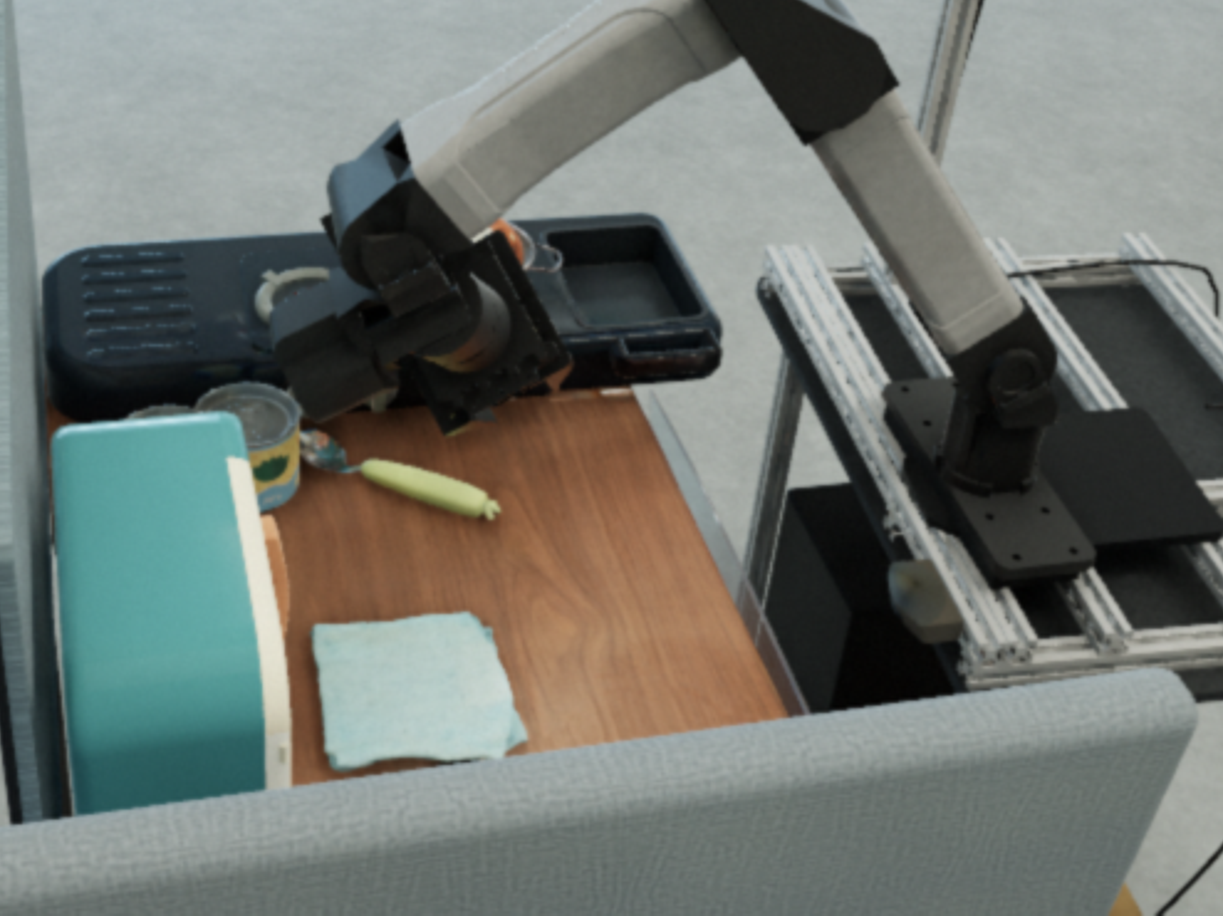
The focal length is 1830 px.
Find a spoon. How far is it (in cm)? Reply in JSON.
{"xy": [389, 476], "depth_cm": 118.7}
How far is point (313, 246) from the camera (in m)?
1.35
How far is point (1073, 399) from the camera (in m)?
1.42
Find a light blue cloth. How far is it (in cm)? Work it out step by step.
Position in the image: (429, 696)
Edge pixels: (321, 699), (507, 683)
Apparent span = √((507 − 321)² + (699 − 683)²) = 187 px
True span ≈ 10.5 cm
Distance = focal length × true span ÷ apparent span = 1830 × 10.5 ÷ 187 = 102.8 cm
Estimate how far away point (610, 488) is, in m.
1.22
